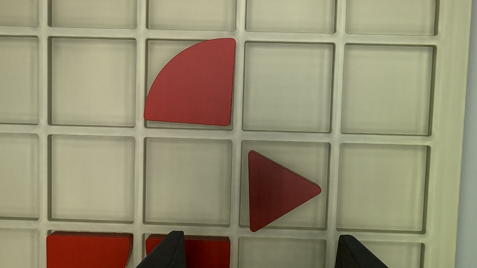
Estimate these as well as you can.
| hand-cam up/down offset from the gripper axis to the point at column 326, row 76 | 26mm up. |
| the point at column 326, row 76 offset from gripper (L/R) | 20mm to the right. |
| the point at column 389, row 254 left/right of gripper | Right. |
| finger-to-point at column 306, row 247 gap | 37mm. |
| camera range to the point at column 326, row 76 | 144mm. |
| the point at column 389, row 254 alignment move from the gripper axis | 40mm to the right, then 23mm down. |
